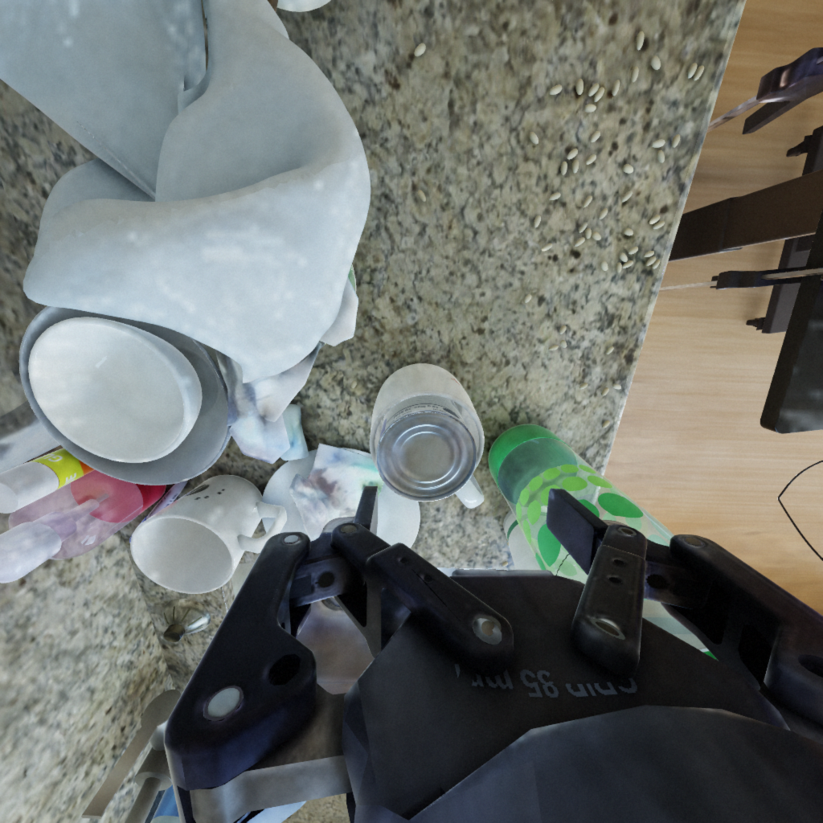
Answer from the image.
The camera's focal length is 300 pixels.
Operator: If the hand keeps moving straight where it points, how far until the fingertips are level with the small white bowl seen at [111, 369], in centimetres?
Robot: Approximately 14.2 centimetres
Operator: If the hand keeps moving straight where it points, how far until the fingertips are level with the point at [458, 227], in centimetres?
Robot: Approximately 14.4 centimetres
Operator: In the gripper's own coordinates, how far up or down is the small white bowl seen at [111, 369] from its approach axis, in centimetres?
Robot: Up by 6.2 centimetres
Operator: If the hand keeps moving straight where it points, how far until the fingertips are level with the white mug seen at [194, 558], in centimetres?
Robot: Approximately 14.1 centimetres
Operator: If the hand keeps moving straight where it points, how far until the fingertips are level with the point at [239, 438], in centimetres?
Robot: Approximately 10.3 centimetres
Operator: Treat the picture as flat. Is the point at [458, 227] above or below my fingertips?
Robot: Above
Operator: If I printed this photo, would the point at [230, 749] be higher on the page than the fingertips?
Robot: No
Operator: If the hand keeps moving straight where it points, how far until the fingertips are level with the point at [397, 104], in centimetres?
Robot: Approximately 13.2 centimetres
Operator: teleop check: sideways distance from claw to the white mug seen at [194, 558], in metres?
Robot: Left by 0.261 metres
